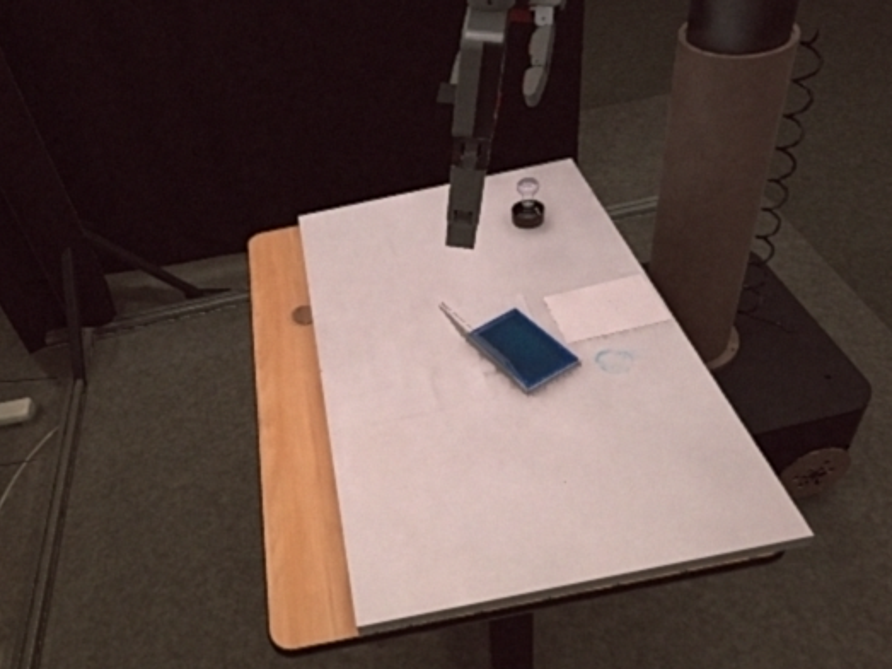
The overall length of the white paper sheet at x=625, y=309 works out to 15 centimeters.
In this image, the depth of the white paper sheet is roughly 113 centimeters.
